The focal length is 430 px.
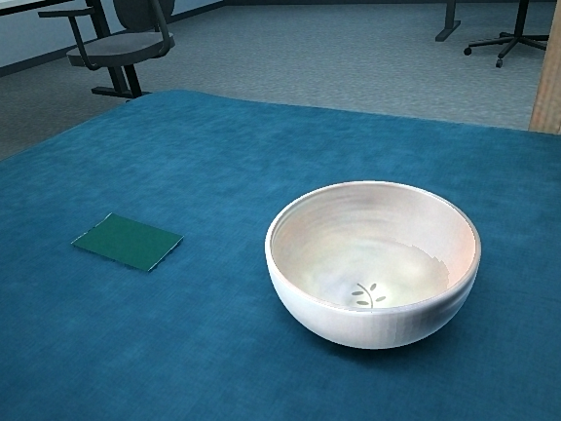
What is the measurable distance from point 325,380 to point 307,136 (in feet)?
1.022

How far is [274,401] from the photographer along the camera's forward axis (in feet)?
0.723

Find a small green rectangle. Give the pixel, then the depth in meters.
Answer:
[110,232], 0.363 meters

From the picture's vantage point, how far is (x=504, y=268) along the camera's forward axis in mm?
280

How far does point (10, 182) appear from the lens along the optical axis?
468mm

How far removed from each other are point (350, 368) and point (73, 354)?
165 mm

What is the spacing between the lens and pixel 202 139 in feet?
1.672

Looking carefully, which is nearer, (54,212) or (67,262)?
(67,262)

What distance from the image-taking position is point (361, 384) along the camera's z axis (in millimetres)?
222

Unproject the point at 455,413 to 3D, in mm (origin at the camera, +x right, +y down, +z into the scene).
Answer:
(84, 98, 204)

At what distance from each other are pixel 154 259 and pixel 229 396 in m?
0.135

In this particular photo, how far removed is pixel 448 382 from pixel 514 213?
0.553 ft

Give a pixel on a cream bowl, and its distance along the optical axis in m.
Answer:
(334, 258), 0.287 m

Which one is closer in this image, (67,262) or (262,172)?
(67,262)

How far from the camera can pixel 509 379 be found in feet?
0.704

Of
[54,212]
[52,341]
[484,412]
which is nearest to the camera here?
[484,412]

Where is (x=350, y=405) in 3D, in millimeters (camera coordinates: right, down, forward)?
(35, 98, 213)

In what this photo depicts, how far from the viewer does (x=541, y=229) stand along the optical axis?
12.12 inches

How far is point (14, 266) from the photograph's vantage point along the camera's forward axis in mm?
342
